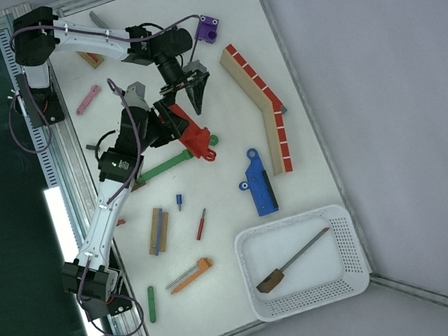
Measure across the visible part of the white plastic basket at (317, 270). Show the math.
Actual span ≈ 35.3 cm
Edges: (242, 280), (359, 243)
Span in the image = √((359 - 242)² + (280 - 243)²) = 123 px
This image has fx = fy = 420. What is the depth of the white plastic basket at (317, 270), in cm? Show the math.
Distance from the camera = focal length · actual span / span in the image = 420 · 35.3 / 123 = 120.5 cm
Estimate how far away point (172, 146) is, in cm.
133.1
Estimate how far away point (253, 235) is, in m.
1.301
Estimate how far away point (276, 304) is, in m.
1.248
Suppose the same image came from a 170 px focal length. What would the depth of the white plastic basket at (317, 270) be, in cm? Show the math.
Distance from the camera = focal length · actual span / span in the image = 170 · 35.3 / 123 = 48.8 cm
